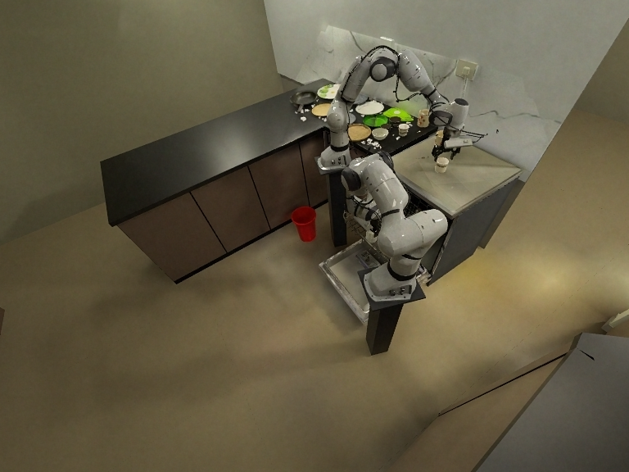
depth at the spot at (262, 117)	2.33 meters
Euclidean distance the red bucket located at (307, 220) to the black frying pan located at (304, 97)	1.13 meters
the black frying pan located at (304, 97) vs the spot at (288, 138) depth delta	0.41 meters
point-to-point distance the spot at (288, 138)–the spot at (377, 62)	0.97 meters
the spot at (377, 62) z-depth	1.22 meters
